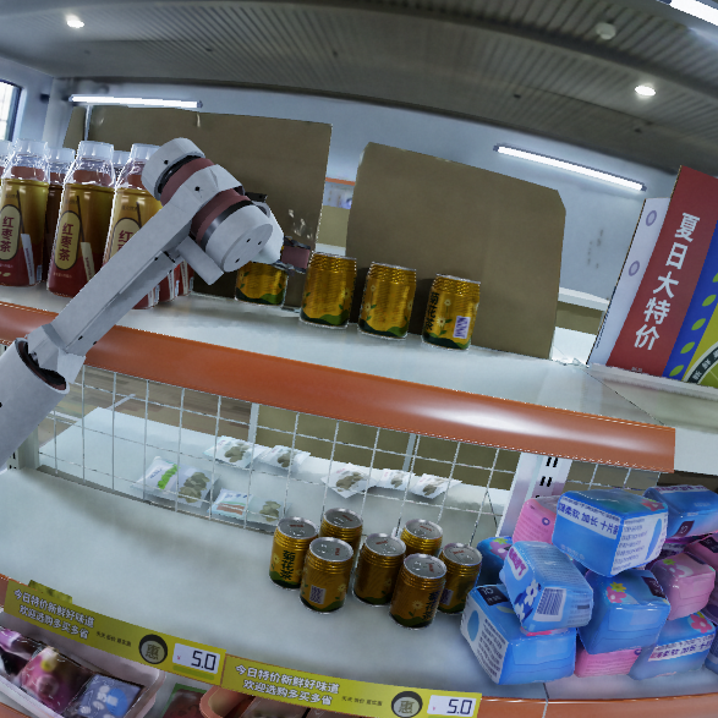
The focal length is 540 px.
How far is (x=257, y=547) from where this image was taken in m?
0.803

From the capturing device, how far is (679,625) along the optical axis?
0.592 meters

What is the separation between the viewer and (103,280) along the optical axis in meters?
0.320

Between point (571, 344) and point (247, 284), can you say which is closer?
point (247, 284)

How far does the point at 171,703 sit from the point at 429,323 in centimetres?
76.9

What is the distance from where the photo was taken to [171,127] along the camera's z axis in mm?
700

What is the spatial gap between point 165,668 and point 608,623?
20.60 inches

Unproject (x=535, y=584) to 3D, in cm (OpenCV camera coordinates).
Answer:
(20.3, 26.1, 56.6)

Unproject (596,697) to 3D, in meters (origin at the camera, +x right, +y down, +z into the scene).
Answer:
(0.301, 0.432, 0.548)

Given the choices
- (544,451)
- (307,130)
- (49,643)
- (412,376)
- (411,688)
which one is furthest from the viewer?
(49,643)

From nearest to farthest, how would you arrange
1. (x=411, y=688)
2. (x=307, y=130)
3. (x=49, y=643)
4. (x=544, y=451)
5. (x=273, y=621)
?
1. (x=544, y=451)
2. (x=411, y=688)
3. (x=273, y=621)
4. (x=307, y=130)
5. (x=49, y=643)

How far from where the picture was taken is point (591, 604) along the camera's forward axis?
1.826 feet

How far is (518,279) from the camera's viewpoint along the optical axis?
72.3cm

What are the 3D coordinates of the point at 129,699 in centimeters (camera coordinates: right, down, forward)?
(-36.0, 53.9, 68.2)

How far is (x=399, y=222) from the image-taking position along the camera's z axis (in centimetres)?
71.8

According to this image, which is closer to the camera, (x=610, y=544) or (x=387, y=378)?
(x=387, y=378)

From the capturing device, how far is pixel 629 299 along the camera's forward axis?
699mm

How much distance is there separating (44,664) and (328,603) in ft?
1.629

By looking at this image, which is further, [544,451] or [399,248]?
[399,248]

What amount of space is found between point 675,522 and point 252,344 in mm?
609

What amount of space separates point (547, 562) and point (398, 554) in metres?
0.201

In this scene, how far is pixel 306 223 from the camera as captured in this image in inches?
28.99

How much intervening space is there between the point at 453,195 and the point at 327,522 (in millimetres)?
494
